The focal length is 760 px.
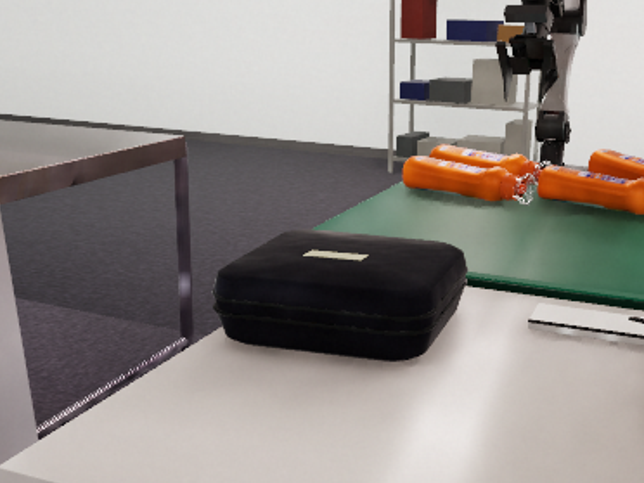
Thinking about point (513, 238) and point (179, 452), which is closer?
point (179, 452)

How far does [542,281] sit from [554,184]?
50.4 cm

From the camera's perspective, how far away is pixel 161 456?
0.704 meters

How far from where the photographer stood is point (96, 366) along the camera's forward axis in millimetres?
2585

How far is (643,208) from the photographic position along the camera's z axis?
1.441 m

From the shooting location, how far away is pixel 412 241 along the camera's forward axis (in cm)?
102.9

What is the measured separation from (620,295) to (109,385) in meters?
1.488

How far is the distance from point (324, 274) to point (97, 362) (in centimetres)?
189.7

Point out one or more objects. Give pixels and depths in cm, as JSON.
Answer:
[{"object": "black case", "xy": [357, 288], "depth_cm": 86.0}]

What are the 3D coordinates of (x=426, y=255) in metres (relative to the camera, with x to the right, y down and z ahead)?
(0.136, 0.018, 0.966)

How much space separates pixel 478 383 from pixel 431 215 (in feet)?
2.271

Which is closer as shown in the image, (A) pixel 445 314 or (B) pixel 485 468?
(B) pixel 485 468

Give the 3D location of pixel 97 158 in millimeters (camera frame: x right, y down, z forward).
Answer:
(-536, -198, 1954)

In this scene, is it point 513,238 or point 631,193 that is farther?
point 631,193

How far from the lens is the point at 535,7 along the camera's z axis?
60.73 inches

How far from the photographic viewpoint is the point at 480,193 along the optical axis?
5.135 feet

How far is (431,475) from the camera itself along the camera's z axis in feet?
2.143

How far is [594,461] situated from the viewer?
2.168ft
